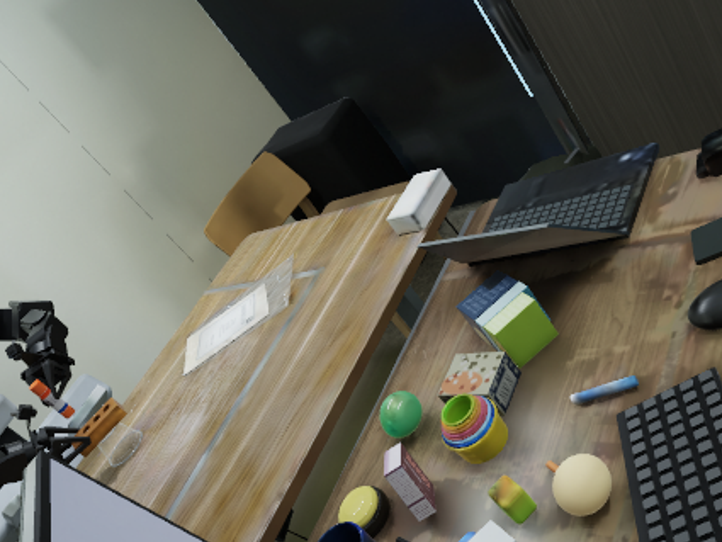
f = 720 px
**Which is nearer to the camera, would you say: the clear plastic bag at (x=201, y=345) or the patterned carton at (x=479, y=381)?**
The patterned carton

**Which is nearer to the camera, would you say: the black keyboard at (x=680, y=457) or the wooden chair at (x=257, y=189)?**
The black keyboard

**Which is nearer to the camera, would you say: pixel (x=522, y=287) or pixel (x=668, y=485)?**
Pixel (x=668, y=485)

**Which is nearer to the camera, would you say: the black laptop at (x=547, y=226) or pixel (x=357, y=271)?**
The black laptop at (x=547, y=226)

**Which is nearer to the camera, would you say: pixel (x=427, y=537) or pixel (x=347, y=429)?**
Pixel (x=427, y=537)

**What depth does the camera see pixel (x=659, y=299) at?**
Around 1010 mm

